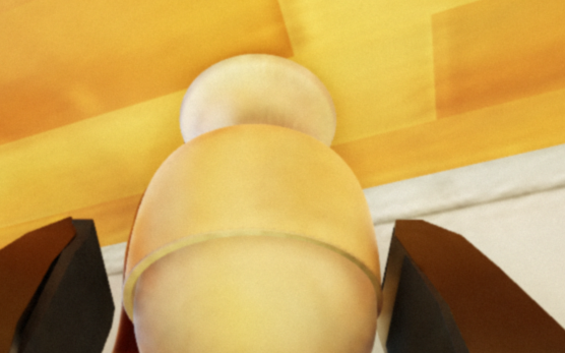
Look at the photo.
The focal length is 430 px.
**Not the pixel distance, the real one: how far is the wooden egg cup @ (245, 143) from the point at (126, 109)?**
5.5 cm.

**Is the point at (173, 21) nearer the camera than the point at (393, 247), or is it the reverse?**
The point at (393, 247).

**How far off is the wooden egg cup @ (245, 143) from whoever took this picture?**
7.3 cm.

**Which object, the point at (129, 40) or the point at (370, 227), has more distance to the camera?**
The point at (129, 40).

**In this image, is the point at (399, 237) over 5.4 cm away from the camera? Return a boolean.**
True

**what depth is the point at (126, 109) at**
11.4 cm.

**How far away from the viewer does the point at (519, 151) sit?**
12.7 cm.

